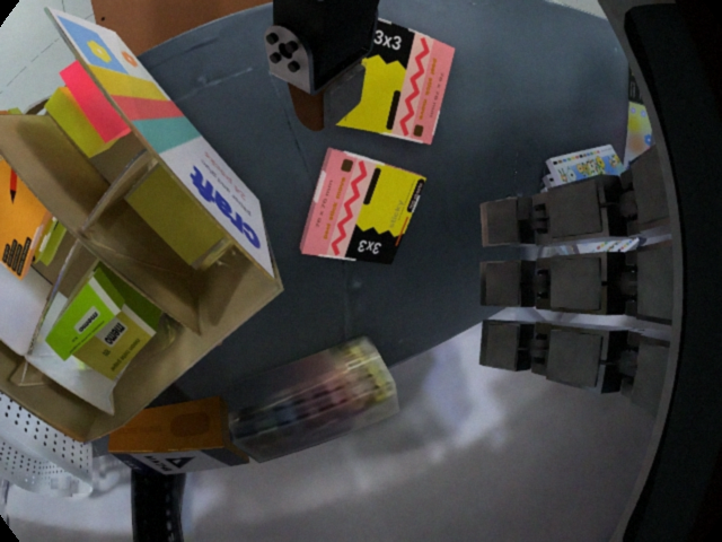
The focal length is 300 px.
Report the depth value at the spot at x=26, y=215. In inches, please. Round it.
I'd estimate 4 in.

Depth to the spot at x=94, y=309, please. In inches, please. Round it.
5 in or so.

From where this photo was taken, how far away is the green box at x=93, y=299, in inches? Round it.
5 in.

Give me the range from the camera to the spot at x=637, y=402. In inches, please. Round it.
Roughly 3 in from the viewpoint.

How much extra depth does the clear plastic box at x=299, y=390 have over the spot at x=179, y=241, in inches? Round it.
Roughly 4 in.

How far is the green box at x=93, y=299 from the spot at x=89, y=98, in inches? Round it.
Somewhere around 4 in.

